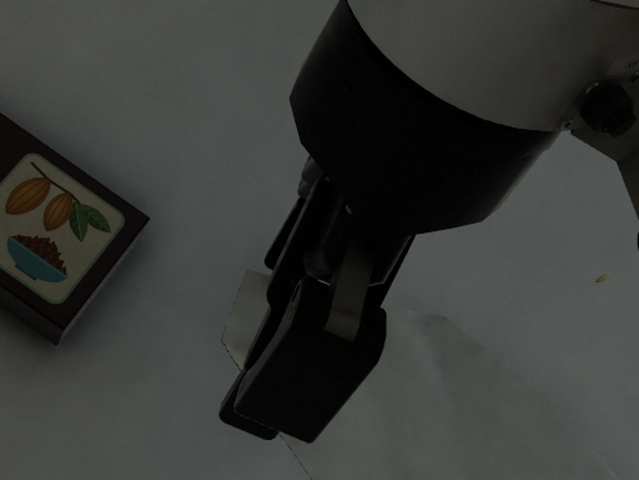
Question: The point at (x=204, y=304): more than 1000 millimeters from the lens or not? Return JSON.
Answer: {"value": false}

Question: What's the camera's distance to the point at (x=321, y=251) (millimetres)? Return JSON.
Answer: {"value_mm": 391}

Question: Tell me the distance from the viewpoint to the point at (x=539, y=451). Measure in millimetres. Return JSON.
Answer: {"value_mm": 513}

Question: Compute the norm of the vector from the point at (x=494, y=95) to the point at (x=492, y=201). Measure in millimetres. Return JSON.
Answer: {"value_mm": 59}

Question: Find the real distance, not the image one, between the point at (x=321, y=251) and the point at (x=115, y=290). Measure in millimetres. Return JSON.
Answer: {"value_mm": 175}

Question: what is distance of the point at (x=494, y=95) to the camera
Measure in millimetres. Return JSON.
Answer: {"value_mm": 329}

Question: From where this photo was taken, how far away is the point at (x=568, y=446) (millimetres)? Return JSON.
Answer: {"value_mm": 517}

